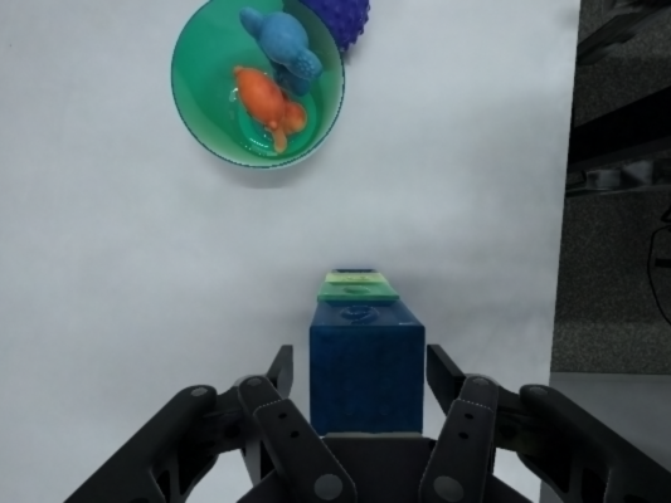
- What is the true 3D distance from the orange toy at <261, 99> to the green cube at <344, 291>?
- around 184 mm
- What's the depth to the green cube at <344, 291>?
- around 210 mm
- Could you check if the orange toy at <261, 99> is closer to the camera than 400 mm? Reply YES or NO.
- YES
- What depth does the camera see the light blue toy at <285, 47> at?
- around 239 mm
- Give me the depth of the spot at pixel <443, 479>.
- around 62 mm
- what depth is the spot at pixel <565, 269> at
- around 975 mm
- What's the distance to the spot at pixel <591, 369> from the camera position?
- around 999 mm
